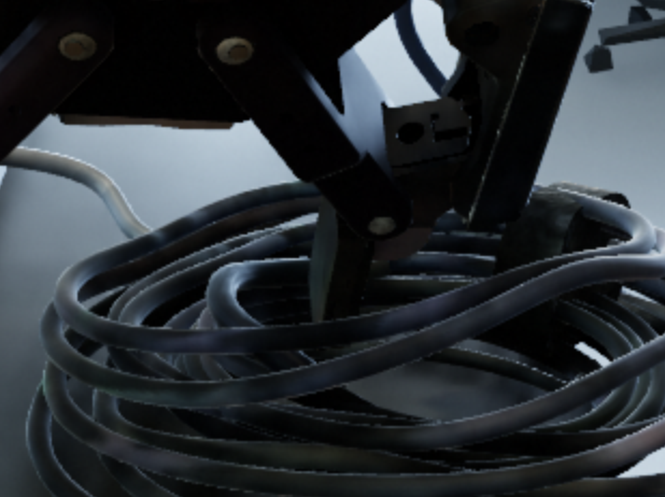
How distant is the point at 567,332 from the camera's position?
44.7 centimetres

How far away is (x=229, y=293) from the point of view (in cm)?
39.4

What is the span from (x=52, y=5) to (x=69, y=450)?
0.131 m

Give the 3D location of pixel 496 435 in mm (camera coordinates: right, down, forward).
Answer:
(29, 34, 339)

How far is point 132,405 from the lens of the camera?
0.423 metres

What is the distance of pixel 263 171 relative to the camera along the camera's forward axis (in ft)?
1.905

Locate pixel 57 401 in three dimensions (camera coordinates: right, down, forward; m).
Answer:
(-0.055, 0.031, 0.374)

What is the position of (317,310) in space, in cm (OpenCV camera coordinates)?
(-0.3, 1.3, 38.0)

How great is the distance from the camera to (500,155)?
0.333 metres

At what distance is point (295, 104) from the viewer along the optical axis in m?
0.314

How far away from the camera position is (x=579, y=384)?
0.344 m

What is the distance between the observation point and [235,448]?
345 millimetres

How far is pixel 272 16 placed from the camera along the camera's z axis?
306 mm
